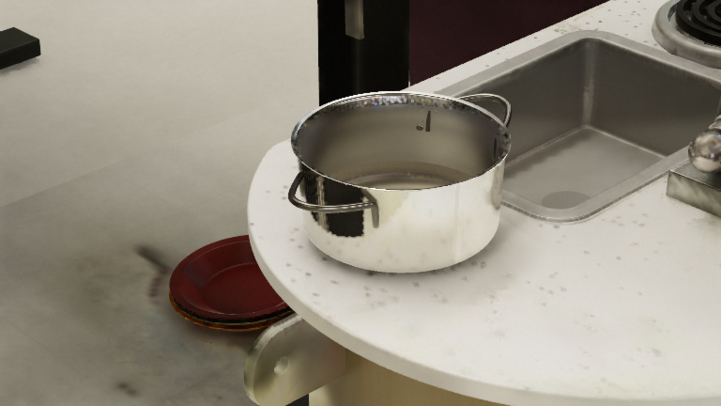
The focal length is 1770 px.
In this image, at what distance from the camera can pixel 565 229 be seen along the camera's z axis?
106.4 cm

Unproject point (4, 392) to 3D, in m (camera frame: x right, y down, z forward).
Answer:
(-0.383, 0.203, 1.902)

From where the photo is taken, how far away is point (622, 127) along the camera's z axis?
4.303ft

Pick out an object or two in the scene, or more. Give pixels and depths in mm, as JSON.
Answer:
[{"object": "silver container", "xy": [401, 164], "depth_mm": 1108}]

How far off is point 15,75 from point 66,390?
2.728 feet

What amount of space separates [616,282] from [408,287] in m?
0.119

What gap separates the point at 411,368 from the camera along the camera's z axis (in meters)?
0.944

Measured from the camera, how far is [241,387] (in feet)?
6.263

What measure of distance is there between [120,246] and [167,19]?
2.341 ft

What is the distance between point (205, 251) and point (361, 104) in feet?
3.356

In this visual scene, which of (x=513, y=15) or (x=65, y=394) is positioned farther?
(x=513, y=15)

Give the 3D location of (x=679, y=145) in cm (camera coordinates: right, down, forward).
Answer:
(23.0, -4.2, 127.9)

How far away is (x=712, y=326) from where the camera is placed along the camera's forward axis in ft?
3.182

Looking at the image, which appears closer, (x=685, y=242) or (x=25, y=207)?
(x=685, y=242)

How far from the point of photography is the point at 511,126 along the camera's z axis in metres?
1.274

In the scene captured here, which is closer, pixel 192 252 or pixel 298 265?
pixel 298 265

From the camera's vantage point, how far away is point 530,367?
3.068 feet

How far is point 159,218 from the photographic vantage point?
2236 mm
